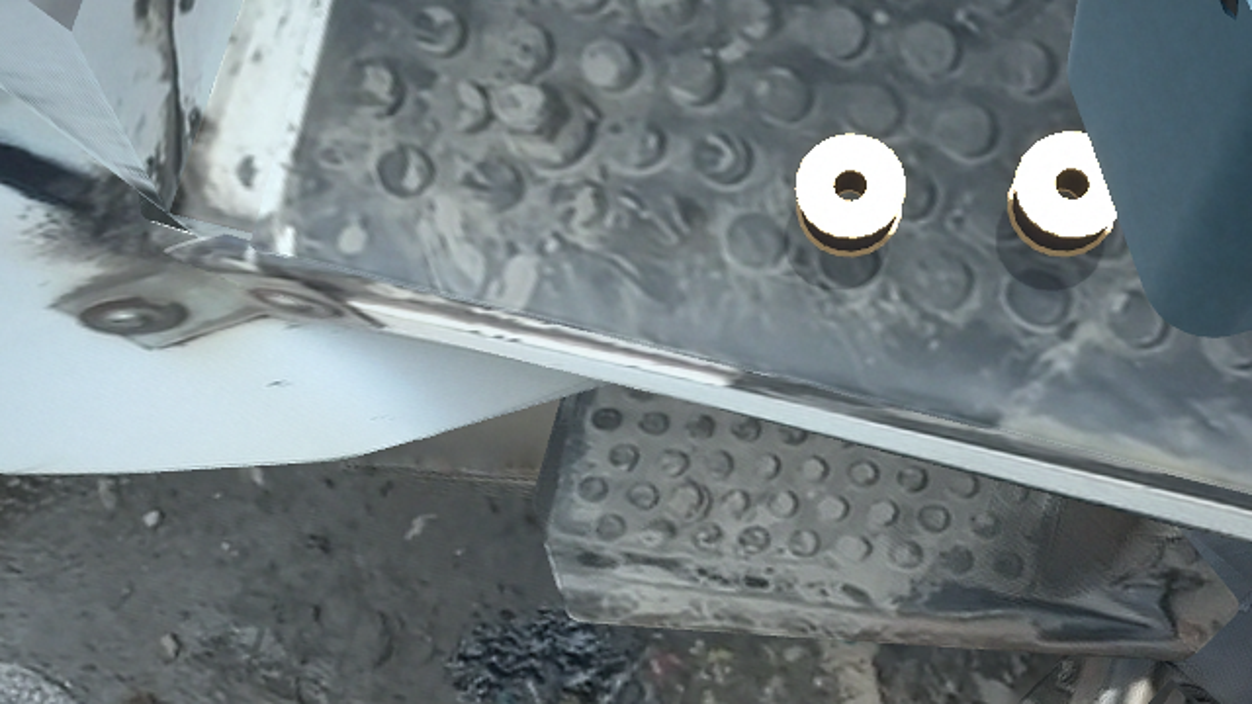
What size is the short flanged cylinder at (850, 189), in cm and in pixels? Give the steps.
Actual size ≈ 3.0 cm
Edges: (850, 135), (850, 256)
Size in the image = 256 − 135 = 121 px
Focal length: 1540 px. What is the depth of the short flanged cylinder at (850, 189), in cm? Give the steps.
Distance = focal length × actual size ÷ size in the image = 1540 × 3.0 ÷ 121 = 38.2 cm
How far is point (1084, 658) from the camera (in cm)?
122.9
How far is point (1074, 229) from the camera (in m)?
0.358
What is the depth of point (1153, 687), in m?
1.218
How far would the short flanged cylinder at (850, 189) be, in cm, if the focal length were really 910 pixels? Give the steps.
Distance = focal length × actual size ÷ size in the image = 910 × 3.0 ÷ 121 = 22.6 cm
